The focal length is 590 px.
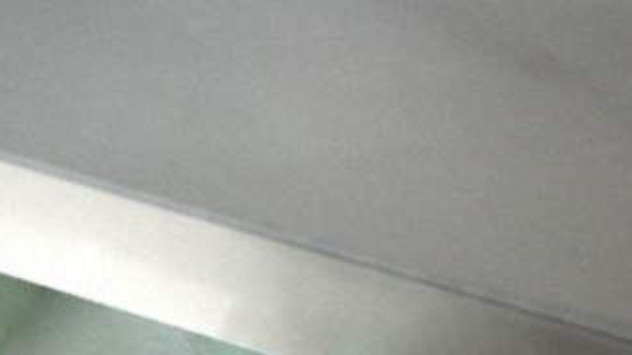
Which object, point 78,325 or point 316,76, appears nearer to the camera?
point 316,76

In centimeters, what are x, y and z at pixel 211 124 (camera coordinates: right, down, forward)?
(-1.9, -1.0, 10.8)

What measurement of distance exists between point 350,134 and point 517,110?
40 mm

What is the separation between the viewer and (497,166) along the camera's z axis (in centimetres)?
11.2

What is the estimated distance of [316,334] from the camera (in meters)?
0.107

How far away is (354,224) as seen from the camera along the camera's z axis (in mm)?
96

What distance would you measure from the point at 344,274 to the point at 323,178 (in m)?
0.018

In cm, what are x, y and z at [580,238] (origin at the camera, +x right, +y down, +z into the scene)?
(4.6, 1.0, 10.2)

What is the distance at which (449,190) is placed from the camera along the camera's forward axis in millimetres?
106

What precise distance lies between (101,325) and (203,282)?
0.218m

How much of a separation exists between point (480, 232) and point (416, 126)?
0.028 meters

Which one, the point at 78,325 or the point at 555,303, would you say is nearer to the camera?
the point at 555,303

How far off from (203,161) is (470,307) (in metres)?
0.050

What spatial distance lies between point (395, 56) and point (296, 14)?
0.088 feet

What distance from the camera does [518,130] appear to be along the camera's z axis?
12.2 cm

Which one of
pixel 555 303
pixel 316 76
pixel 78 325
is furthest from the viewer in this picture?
pixel 78 325

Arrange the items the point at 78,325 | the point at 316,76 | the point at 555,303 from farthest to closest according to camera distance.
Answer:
the point at 78,325 → the point at 316,76 → the point at 555,303

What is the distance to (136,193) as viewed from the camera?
0.094 m

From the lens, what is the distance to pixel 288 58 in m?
0.128

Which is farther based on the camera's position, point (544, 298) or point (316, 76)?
point (316, 76)

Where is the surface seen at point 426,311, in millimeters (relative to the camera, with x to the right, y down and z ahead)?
(18, 21, 95)

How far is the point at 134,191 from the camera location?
9.4 cm

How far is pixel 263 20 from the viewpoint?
0.138 meters
